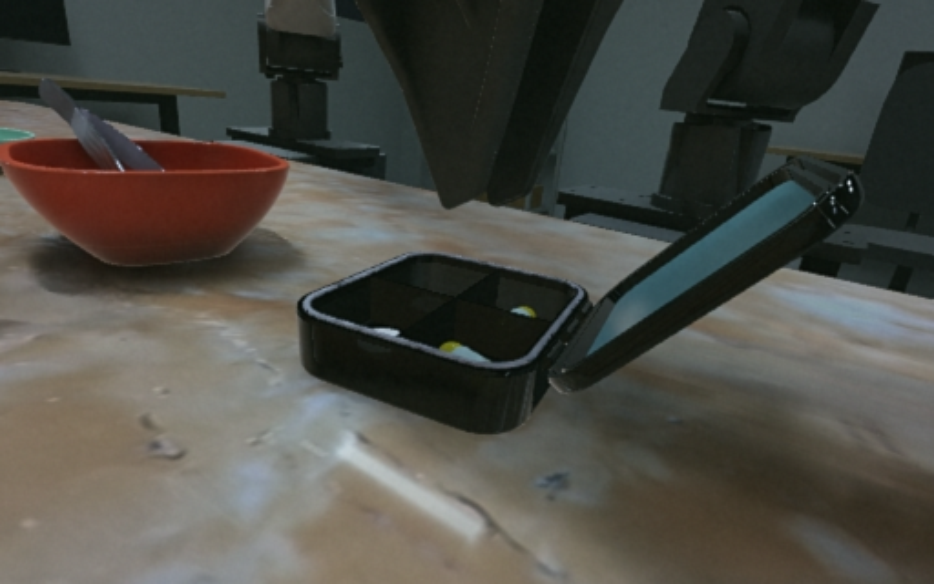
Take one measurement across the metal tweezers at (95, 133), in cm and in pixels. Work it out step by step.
Physical size ≈ 1.5 cm
Endpoints: (84, 148), (105, 121)
Apparent size = √((105 − 84)² + (148 − 121)²) = 34 px
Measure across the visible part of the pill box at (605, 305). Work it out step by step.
Physical size ≈ 10.2 cm
Endpoints: (316, 377), (796, 258)
Apparent size = √((796 − 316)² + (377 − 258)²) = 495 px
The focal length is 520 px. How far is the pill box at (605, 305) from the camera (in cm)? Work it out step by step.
Depth = focal length × physical size / apparent size = 520 × 10.2 / 495 = 10.7 cm
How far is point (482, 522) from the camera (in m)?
0.091
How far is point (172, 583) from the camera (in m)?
0.075
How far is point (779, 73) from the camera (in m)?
0.299
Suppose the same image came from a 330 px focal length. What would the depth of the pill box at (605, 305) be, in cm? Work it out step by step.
Depth = focal length × physical size / apparent size = 330 × 10.2 / 495 = 6.8 cm
